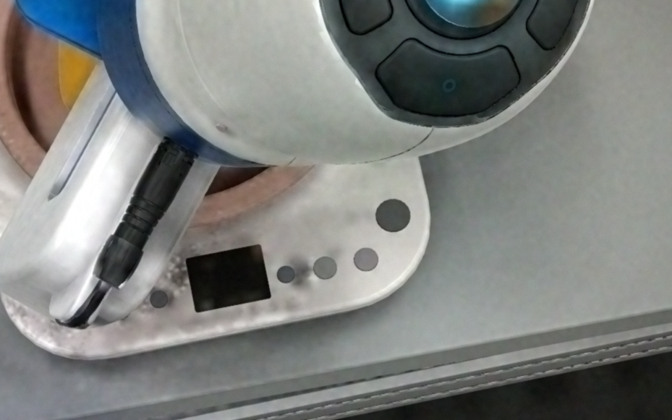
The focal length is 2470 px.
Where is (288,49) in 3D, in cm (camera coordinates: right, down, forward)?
(-1.1, -3.7, 57.7)

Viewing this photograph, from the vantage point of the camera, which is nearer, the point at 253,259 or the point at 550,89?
the point at 253,259

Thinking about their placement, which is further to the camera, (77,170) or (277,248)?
(277,248)

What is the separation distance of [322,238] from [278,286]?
0.02m

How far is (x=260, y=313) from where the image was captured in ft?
2.78

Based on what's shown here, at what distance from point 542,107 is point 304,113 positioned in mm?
327

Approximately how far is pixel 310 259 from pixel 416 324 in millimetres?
51

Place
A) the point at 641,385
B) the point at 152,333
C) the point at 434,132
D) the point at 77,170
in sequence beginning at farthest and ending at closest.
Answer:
the point at 641,385 → the point at 152,333 → the point at 77,170 → the point at 434,132

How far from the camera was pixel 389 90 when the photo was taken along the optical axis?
571 mm

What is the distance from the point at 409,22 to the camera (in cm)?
56.5

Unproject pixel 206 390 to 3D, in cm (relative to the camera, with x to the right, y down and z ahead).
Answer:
(-4.6, 6.4, 87.4)

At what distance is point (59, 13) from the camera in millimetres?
758

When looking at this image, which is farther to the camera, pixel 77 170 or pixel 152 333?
pixel 152 333

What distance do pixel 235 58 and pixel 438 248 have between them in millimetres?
297

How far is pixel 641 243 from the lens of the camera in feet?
2.92

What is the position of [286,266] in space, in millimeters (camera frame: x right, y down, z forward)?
(-17, 19, 853)

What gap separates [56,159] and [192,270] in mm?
102

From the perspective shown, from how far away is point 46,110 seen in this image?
872 millimetres

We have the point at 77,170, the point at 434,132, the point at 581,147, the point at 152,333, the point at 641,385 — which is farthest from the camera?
the point at 641,385

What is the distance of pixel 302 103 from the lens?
0.59 metres

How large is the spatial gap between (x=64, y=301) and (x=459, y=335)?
200 mm

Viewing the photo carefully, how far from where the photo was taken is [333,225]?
0.86 metres

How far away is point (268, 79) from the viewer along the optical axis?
59.3 centimetres
